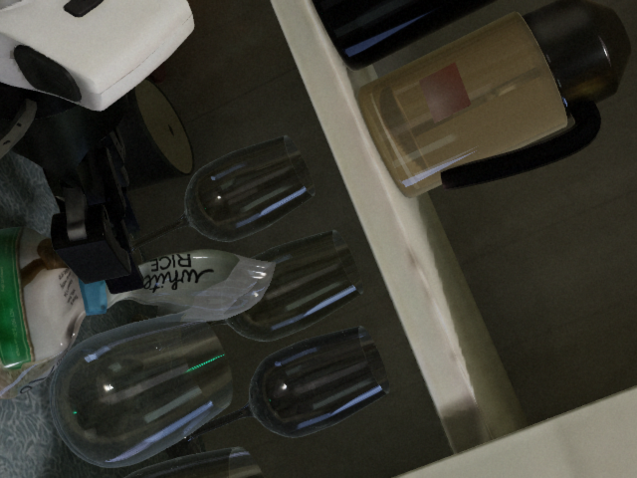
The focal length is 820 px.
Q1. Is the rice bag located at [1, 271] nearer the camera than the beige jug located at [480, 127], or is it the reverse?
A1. The beige jug.

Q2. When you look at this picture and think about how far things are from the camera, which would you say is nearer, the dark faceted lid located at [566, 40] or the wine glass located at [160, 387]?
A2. The dark faceted lid.

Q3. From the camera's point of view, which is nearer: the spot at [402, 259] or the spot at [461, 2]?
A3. The spot at [402, 259].

